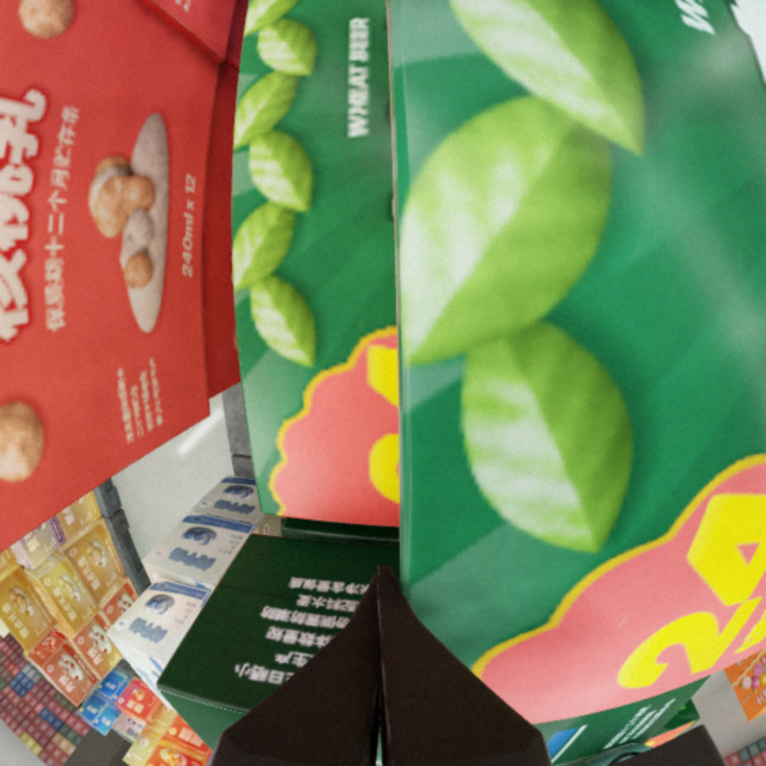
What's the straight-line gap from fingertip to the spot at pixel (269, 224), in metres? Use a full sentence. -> Measured from the fingertips, the spot at pixel (269, 224) is 0.175 metres away.
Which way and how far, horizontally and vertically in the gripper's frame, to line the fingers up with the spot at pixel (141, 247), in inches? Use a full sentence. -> To line the gripper up with the spot at pixel (141, 247) in its own frame, it should move 7.2 inches to the left and 5.0 inches up.
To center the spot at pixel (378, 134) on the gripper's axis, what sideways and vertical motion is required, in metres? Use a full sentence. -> In the tool frame, pointing the fingers straight at the spot at pixel (378, 134) calls for a shift of 0.004 metres to the left and 0.166 metres up.
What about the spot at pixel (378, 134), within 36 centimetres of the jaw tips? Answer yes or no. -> Yes.
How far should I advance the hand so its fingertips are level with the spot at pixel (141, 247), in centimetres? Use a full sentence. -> Ignoring sideways offset, the spot at pixel (141, 247) is ahead of the fingertips along the gripper's pointing direction by 16.0 centimetres.
